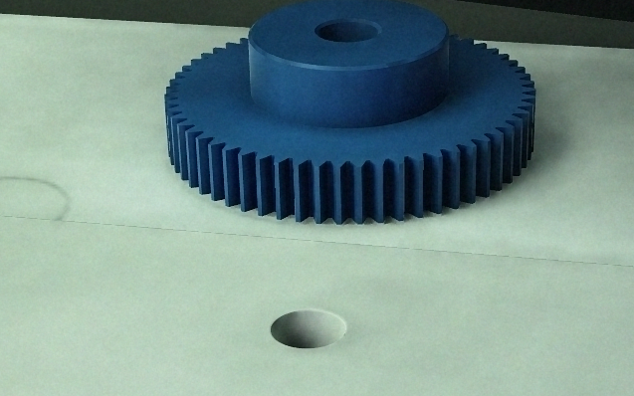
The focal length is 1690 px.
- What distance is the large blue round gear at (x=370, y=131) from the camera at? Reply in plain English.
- Depth: 0.267 meters.
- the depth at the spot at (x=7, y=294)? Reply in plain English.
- Around 0.215 meters.
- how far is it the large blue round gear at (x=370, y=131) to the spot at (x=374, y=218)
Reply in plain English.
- Looks like 0.015 meters.
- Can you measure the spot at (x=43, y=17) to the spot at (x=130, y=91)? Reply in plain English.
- It's about 0.046 meters.
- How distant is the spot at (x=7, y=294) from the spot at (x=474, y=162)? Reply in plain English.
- Around 0.082 meters.
